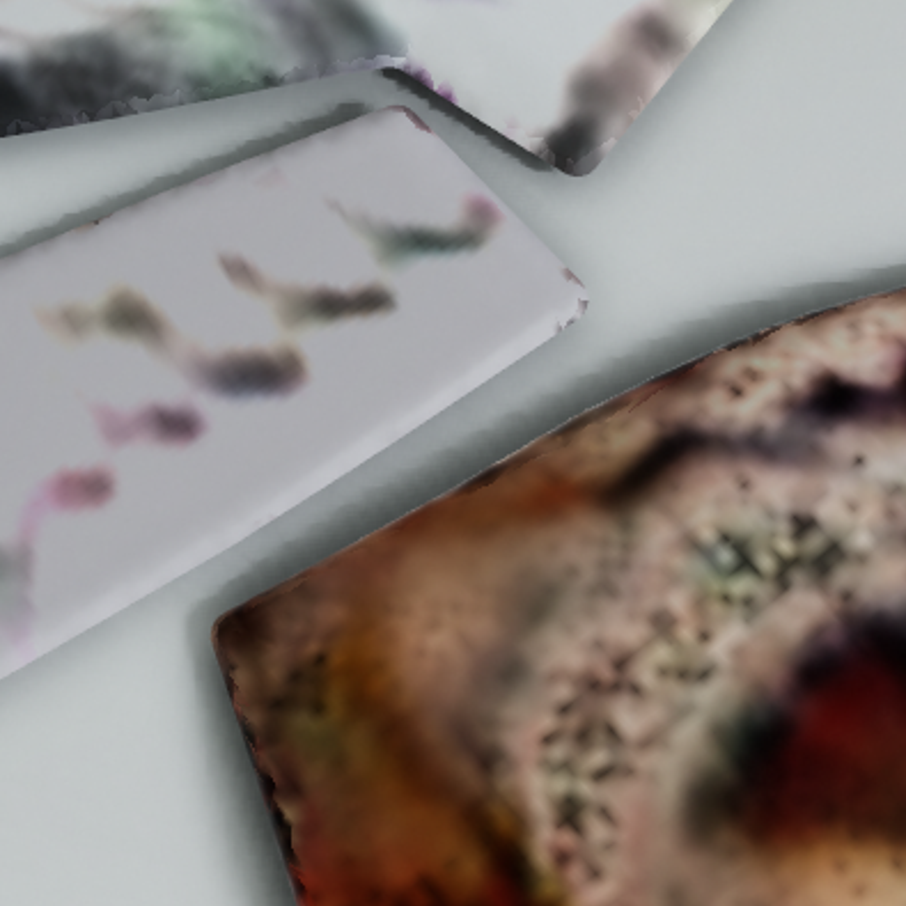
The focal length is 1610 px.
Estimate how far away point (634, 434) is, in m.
0.248
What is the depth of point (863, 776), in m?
0.225
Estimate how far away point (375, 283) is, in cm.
25.8
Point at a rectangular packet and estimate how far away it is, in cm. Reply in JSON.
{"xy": [372, 246], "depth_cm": 25.9}
